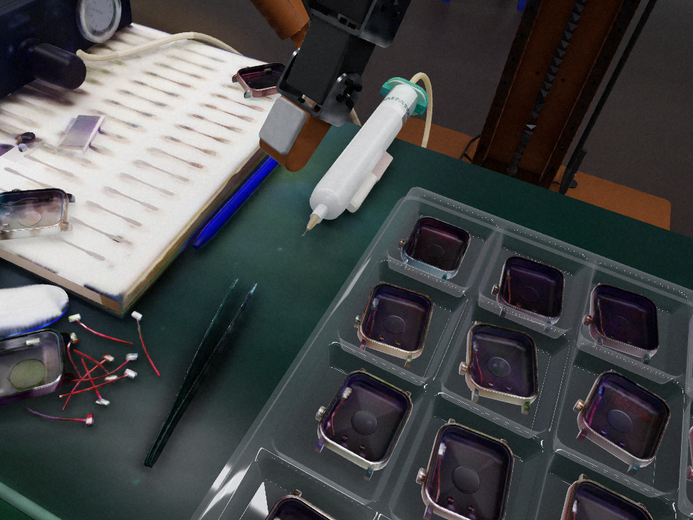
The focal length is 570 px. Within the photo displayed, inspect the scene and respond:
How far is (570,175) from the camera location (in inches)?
37.90

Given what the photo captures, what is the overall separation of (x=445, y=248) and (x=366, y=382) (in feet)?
0.390

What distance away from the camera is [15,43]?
404mm

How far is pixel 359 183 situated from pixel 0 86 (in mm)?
276

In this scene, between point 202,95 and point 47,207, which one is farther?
point 202,95

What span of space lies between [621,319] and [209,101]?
1.084 ft

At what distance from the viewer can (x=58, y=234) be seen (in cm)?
33.5

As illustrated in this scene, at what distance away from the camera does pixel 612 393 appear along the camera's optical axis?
320mm

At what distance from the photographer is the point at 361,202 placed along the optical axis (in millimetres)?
394

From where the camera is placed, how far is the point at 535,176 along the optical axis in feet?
3.373

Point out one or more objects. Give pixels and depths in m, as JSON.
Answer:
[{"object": "long blue rod", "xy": [250, 186], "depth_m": 0.393}]

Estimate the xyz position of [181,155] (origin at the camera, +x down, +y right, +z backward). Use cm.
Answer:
(-7.4, -11.7, -39.8)

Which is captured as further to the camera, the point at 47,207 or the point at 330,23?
the point at 47,207

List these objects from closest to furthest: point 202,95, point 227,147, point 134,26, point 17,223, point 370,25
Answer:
point 370,25 < point 17,223 < point 227,147 < point 202,95 < point 134,26

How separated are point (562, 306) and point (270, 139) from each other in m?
0.197

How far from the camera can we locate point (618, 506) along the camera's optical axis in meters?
0.276

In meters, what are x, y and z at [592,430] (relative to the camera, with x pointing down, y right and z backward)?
(0.084, 0.121, -0.294)

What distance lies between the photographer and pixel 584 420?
29.8cm
